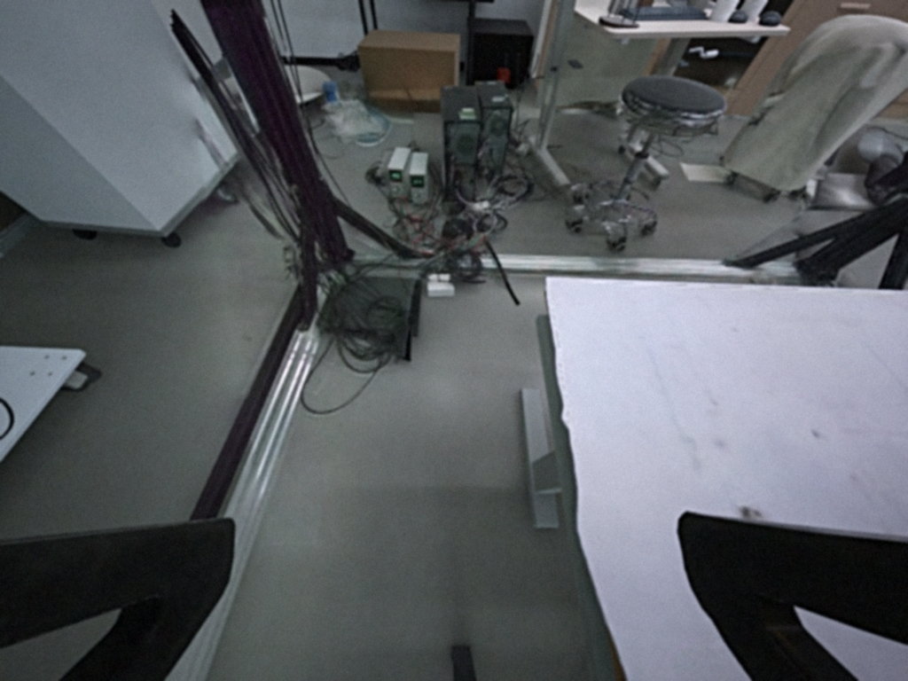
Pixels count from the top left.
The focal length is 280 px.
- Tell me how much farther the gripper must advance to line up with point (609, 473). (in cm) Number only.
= 27
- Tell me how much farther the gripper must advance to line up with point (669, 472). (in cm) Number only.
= 27
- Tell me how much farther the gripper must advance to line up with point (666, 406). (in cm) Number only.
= 30
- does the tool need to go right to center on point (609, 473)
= Yes
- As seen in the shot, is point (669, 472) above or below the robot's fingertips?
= Above
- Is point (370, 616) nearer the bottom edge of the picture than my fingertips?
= Yes
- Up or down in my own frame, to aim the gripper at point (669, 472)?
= down
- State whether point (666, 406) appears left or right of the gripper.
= right
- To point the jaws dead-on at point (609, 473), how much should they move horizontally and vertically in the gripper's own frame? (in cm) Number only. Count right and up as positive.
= 17, -8
